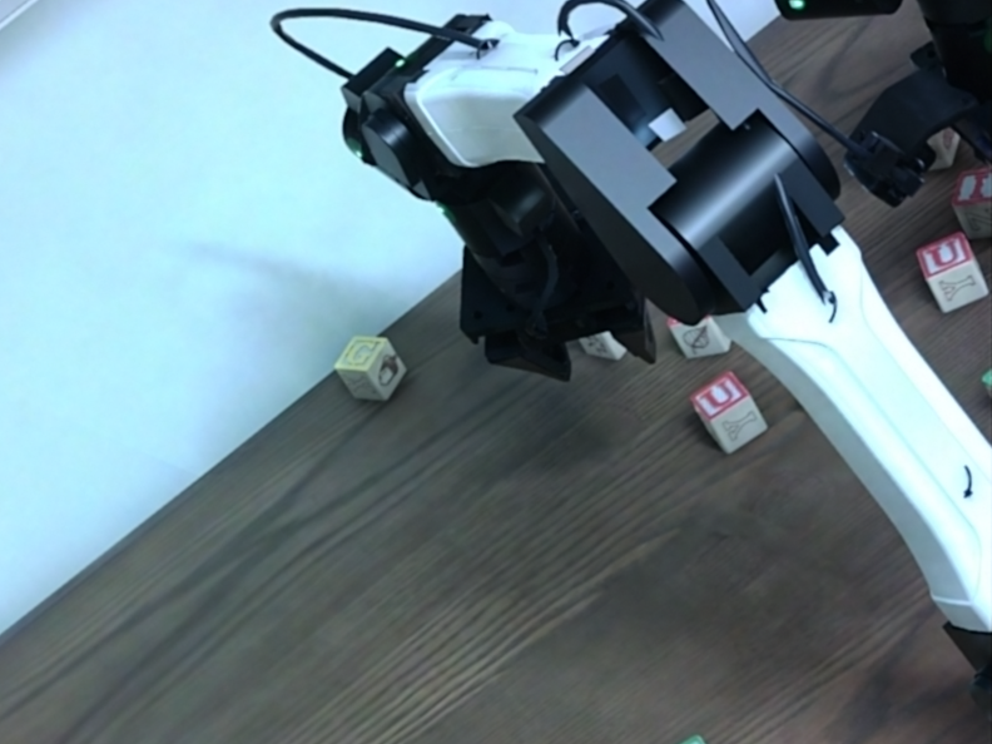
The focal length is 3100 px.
### I'm curious how wide the block near column 362, row 377 is.
[A] 0.02 metres
[B] 0.04 metres
B

